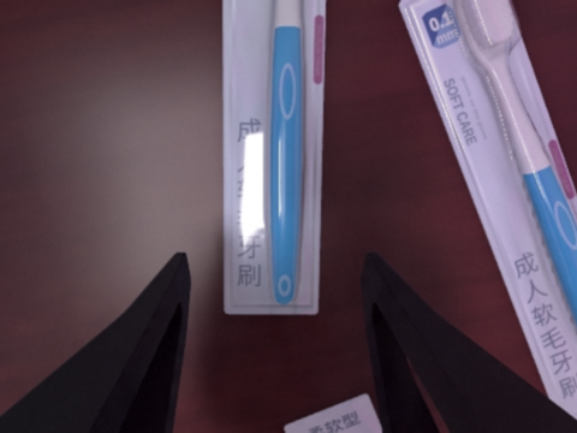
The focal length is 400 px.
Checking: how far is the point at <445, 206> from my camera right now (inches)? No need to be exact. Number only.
7
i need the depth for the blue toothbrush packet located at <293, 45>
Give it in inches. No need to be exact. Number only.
6
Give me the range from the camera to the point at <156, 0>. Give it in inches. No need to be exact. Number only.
6
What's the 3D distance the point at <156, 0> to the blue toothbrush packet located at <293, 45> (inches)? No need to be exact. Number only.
2
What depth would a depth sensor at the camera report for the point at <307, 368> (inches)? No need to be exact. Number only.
7
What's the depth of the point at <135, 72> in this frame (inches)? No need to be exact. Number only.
6
